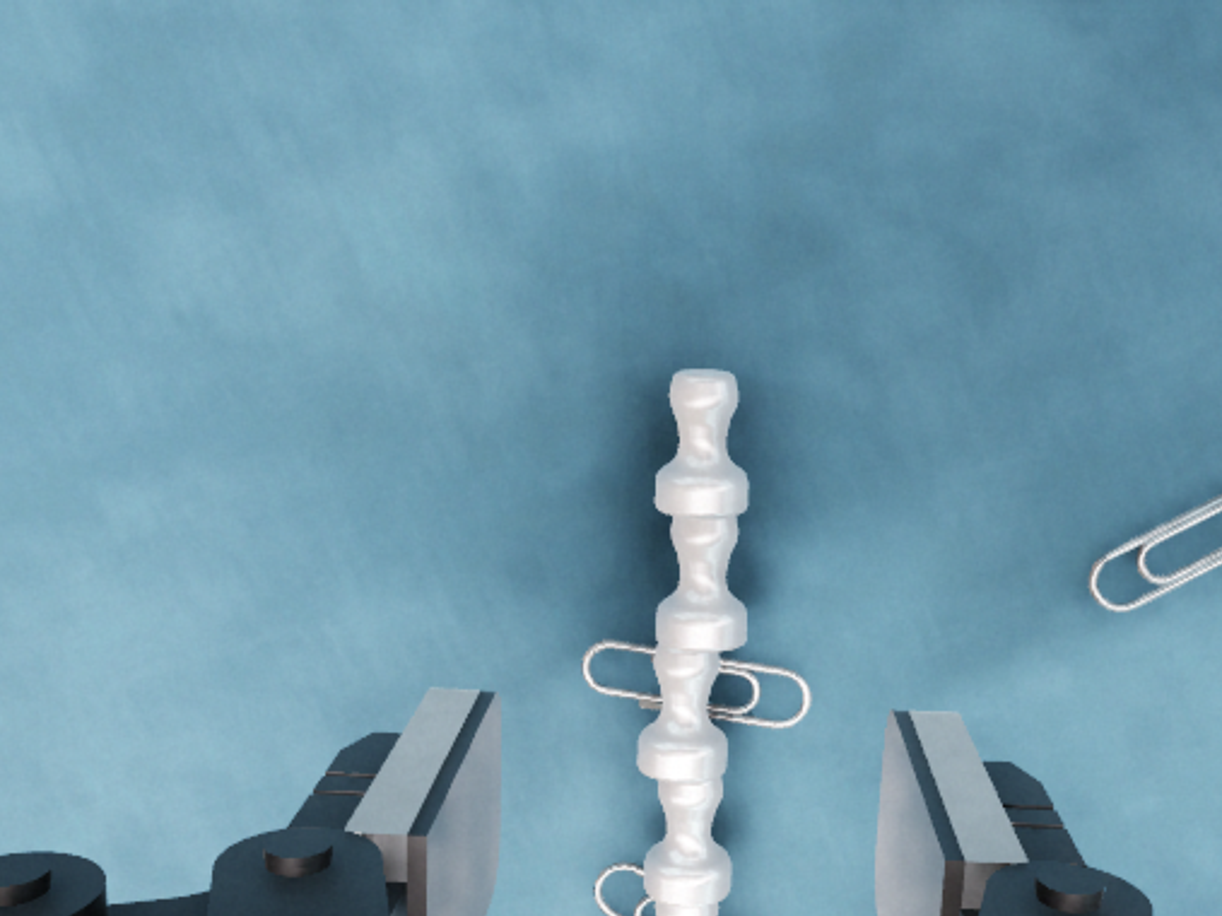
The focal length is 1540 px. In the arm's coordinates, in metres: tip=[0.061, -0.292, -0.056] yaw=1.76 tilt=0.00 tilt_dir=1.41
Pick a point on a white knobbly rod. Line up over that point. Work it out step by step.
White knobbly rod: at (688, 895)
Going straight down, the gripper lands at: (693, 714)
Offset right in the picture ~ 0.001 m
Offset up in the picture ~ -0.023 m
Picture right, in the arm's axes = (cos(yaw), sin(yaw)) = (cos(1.76), sin(1.76)) = (-0.188, 0.982)
Picture up, in the arm's axes = (-sin(yaw), cos(yaw)) = (-0.982, -0.188)
Move = offset right * picture right + offset up * picture up = 0.001 * (-0.188, 0.982) + (-0.023) * (-0.982, -0.188) = (0.022, 0.005) m
Target = tip + move = (0.061, -0.292) + (0.022, 0.005) = (0.083, -0.287) m
Length of the move = sqrt(0.022**2 + 0.005**2) = 0.023 m
Lined up already (within 0.02 m)? 0.023 >= 0.02, so no
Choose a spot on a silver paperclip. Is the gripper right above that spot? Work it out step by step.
Silver paperclip: at (1146, 543)
Going straight down, the gripper lands at: (693, 714)
Offset right in the picture ~ 0.054 m
Offset up in the picture ~ 0.020 m
Picture right, in the arm's axes = (cos(yaw), sin(yaw)) = (cos(1.76), sin(1.76)) = (-0.188, 0.982)
Picture up, in the arm's axes = (-sin(yaw), cos(yaw)) = (-0.982, -0.188)
Move = offset right * picture right + offset up * picture up = 0.054 * (-0.188, 0.982) + 0.020 * (-0.982, -0.188) = (-0.030, 0.049) m
Target = tip + move = (0.061, -0.292) + (-0.030, 0.049) = (0.031, -0.243) m
Length of the move = sqrt((-0.030)**2 + 0.049**2) = 0.057 m
Lined up (within 0.02 m)? 0.057 >= 0.02, so no
